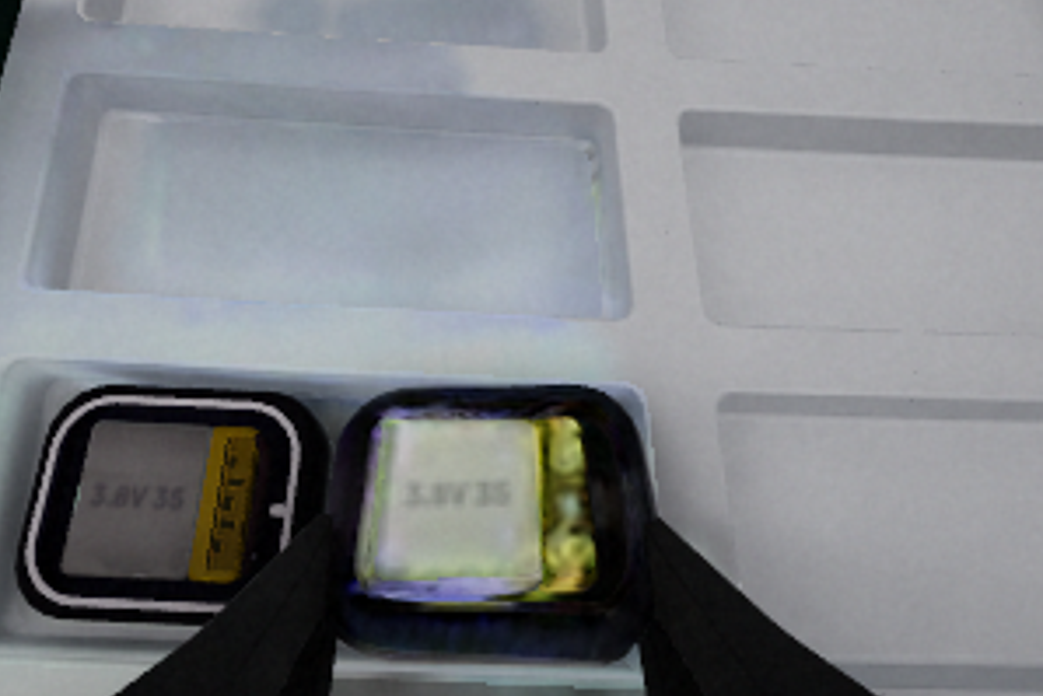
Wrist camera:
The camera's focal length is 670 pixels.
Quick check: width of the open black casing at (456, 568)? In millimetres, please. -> Approx. 46 millimetres.
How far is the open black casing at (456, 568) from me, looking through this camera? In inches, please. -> Approx. 3.7 inches.
